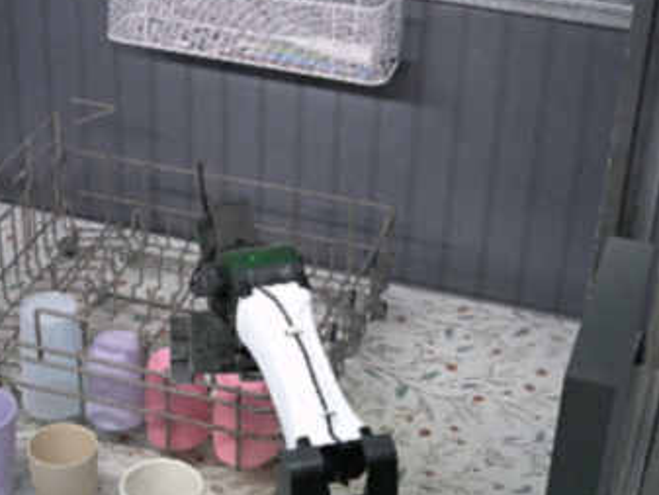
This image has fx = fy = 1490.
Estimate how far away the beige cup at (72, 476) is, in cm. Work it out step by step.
Real size ~ 7.3 cm
Edges: (31, 476), (97, 476)
Apparent size = 97 - 31 = 66 px
Depth = focal length * real size / apparent size = 1490 * 7.3 / 66 = 164.8 cm
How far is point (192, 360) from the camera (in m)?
1.471
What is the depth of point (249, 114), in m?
2.142
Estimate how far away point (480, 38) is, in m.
1.951
